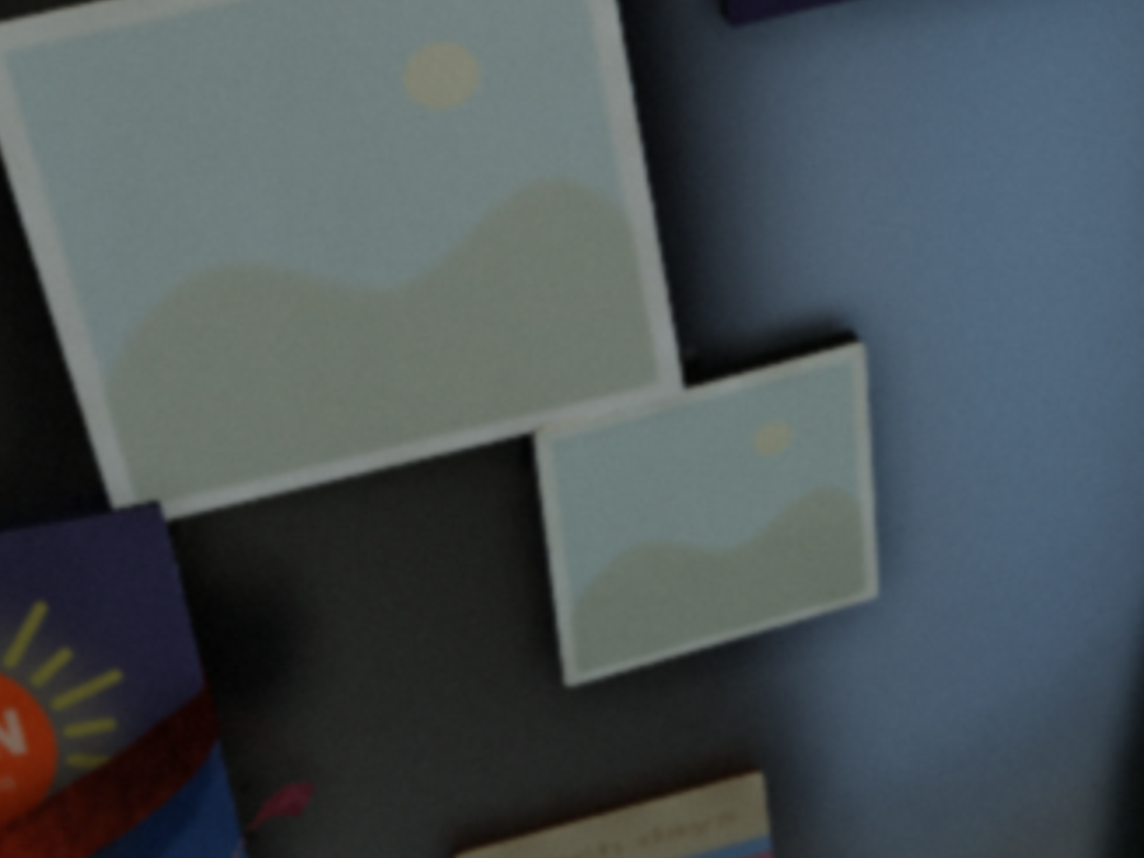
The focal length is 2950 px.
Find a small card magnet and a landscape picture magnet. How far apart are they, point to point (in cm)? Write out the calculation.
Small card magnet: at (687, 516), depth ≈ 51.0 cm
Landscape picture magnet: at (334, 148), depth ≈ 45.8 cm
Offset in the image plane ≈ 8.6 cm
Depth offset = 51.0 − 45.8 = 5.2 cm
Distance = √(offset in the image plane² + depth offset²) = √(8.6² + 5.2²) = 10.0 cm
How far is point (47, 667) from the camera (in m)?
0.49
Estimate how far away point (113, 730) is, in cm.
50.3
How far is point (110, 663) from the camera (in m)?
0.50
